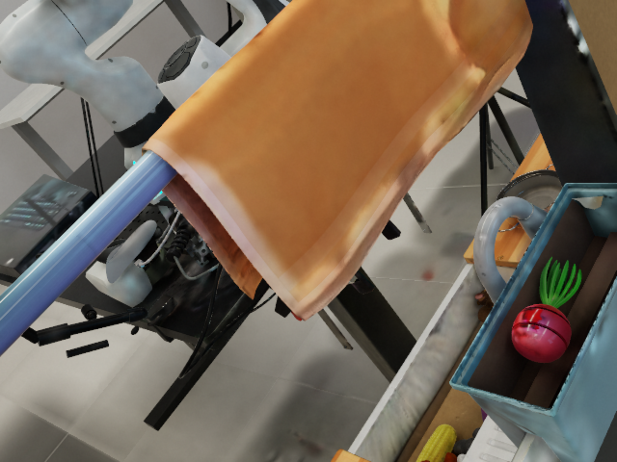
the orange towel at x=325, y=115 depth value:
44 centimetres
farthest of the spot at pixel x=199, y=332 and the yellow long toy at x=434, y=450:
the spot at pixel x=199, y=332
closer one (the spot at pixel x=131, y=404, the tap spout at x=494, y=287):
the tap spout at x=494, y=287
depth at the spot at pixel x=405, y=276:
197 centimetres
